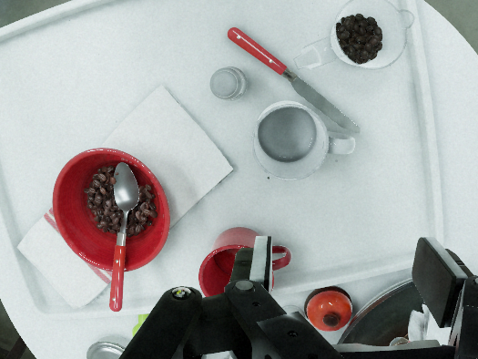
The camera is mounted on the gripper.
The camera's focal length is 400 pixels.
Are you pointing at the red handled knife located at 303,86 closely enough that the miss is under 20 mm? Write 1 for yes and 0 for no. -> 0
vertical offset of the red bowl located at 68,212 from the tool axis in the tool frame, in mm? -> 103 mm down
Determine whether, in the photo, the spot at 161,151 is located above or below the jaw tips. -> above
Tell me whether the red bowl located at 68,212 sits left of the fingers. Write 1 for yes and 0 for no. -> 1
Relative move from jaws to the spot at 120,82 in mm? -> 238 mm to the left / 62 mm up / 343 mm forward
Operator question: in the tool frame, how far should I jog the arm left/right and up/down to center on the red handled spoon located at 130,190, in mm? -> 226 mm to the left / 80 mm down
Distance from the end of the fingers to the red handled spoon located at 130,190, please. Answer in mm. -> 400 mm
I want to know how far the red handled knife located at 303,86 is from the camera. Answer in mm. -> 488 mm
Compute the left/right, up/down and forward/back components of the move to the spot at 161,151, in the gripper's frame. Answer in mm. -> 183 mm to the left / 30 mm down / 336 mm forward
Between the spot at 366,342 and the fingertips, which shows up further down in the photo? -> the spot at 366,342
